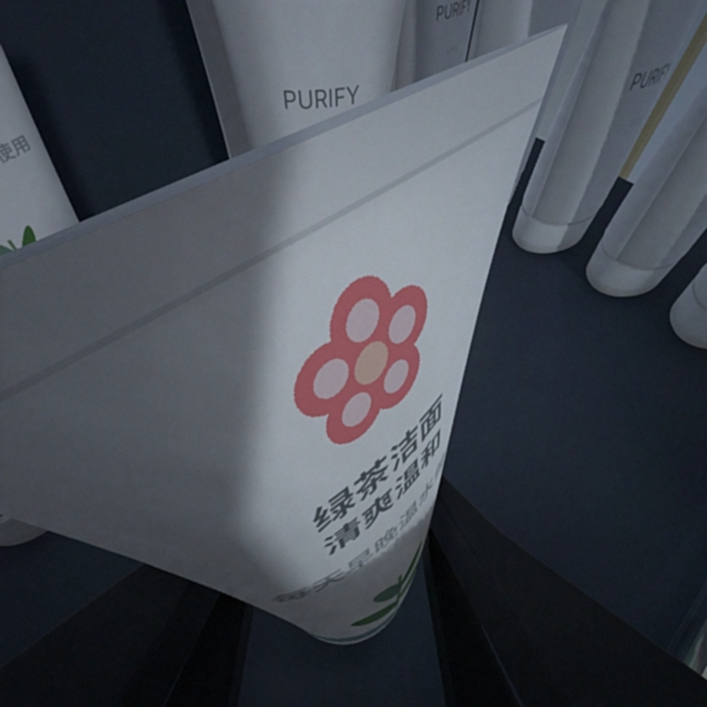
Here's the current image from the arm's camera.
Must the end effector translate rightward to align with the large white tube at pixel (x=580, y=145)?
yes
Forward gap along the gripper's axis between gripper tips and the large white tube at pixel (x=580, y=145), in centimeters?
Estimated 14.3 cm.
